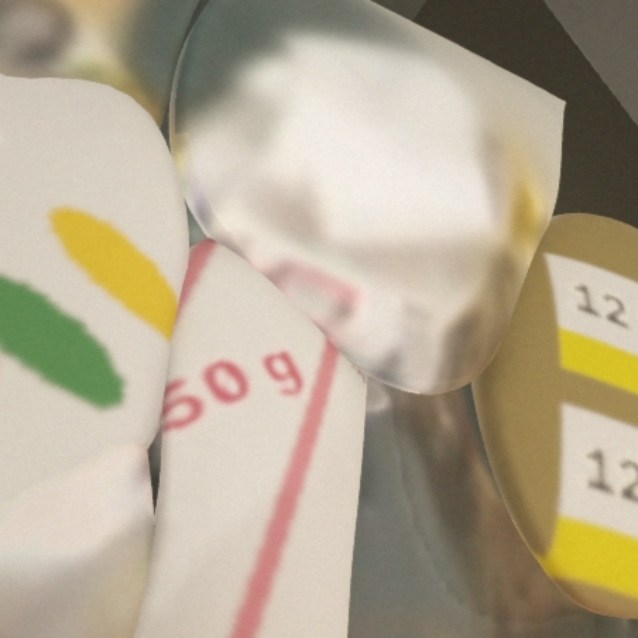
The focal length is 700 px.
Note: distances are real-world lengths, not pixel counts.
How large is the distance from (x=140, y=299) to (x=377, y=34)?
18.4 centimetres

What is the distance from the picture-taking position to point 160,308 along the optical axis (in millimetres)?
230

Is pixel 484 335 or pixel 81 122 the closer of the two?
pixel 81 122

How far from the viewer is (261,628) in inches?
7.42

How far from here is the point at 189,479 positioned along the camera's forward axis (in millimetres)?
205

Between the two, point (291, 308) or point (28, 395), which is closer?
point (28, 395)

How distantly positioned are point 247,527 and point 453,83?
0.764 feet

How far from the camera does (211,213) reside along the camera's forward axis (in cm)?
26.3

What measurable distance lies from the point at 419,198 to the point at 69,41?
141 millimetres

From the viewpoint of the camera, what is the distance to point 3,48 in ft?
0.786

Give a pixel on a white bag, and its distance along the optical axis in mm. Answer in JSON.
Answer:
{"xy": [326, 113], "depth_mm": 284}

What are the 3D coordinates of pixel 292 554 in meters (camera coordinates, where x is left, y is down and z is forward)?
(0.008, 0.069, 0.204)

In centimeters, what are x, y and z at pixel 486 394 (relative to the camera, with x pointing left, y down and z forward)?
(-7.0, 3.2, 29.0)

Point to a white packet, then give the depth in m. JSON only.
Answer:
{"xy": [267, 397], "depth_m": 0.226}

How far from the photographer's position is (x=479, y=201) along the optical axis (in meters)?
0.300

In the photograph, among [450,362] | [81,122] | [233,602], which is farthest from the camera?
[450,362]

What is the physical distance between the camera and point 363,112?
29.0cm

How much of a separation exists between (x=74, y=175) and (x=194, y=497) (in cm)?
11.0

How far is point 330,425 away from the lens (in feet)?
0.775
